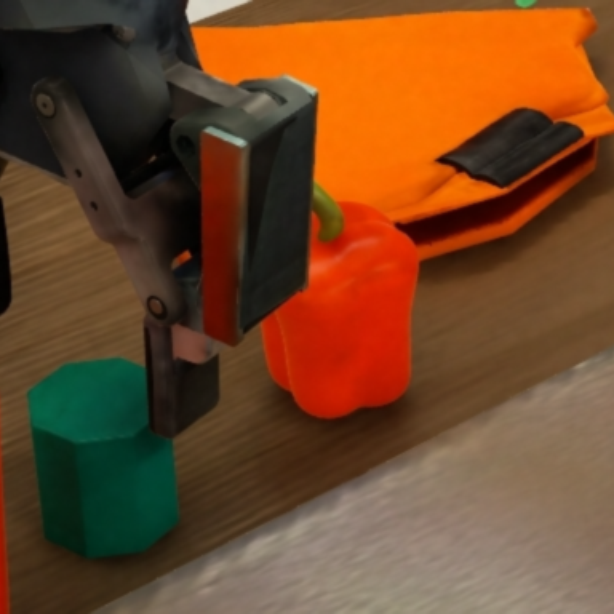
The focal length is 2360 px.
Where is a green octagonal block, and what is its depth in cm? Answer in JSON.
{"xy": [114, 477], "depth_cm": 62.7}
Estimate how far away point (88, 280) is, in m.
0.758
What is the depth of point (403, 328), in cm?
67.9
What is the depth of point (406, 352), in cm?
68.7
